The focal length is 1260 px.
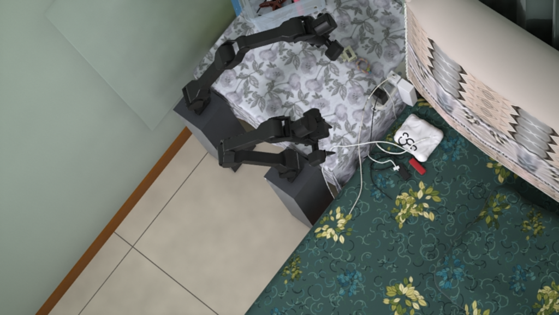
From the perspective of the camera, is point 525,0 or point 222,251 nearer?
point 525,0

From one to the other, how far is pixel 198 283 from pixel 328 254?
2.549ft

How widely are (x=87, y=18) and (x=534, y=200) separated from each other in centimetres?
164.0

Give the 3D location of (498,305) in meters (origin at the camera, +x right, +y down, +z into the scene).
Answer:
(0.721, 0.488, 4.138)

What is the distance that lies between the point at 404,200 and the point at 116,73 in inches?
43.53

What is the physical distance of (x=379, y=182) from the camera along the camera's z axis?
14.663 ft

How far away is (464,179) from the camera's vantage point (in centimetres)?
441.3

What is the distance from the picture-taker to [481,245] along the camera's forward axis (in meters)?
4.21

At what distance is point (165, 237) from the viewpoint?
509.0 cm

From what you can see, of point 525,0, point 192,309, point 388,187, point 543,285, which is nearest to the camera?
point 525,0

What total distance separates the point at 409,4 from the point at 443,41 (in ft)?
0.57

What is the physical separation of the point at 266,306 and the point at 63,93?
102.2 cm

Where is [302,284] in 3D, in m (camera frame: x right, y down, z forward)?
(0.081, 0.444, 4.416)

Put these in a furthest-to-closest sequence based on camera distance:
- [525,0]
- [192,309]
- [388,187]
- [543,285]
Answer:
[192,309] > [388,187] > [543,285] > [525,0]

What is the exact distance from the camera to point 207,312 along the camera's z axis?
4.96 m

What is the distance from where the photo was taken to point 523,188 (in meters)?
4.36

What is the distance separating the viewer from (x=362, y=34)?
4577mm

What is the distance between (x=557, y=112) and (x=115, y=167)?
1.85 m

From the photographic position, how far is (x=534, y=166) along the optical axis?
4.03 metres

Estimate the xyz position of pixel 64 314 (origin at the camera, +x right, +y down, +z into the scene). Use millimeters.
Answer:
(-867, 632, 5078)

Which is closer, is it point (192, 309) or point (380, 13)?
point (380, 13)

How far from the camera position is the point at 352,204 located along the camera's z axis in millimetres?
4465

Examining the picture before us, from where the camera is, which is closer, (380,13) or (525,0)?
(525,0)
